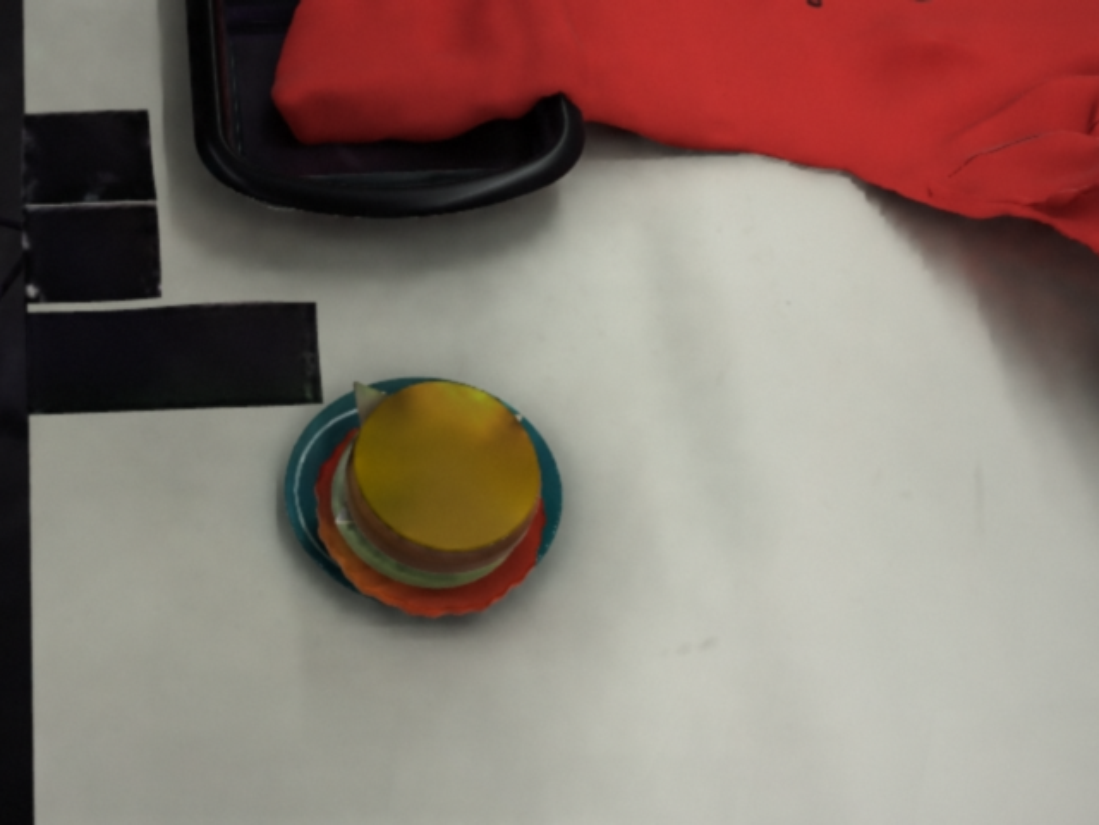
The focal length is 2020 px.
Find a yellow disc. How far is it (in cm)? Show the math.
Location: (474, 490)
Edge pixels: (354, 466), (539, 466)
Size in pixels = 539 - 354 = 185 px
Real size ≈ 6.4 cm
Depth = focal length · real size / size in pixels = 2020 · 6.4 / 185 = 69.9 cm
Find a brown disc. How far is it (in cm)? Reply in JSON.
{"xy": [382, 540], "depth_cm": 66.7}
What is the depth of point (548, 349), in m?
0.778
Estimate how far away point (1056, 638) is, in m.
0.725
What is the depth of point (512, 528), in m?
0.676
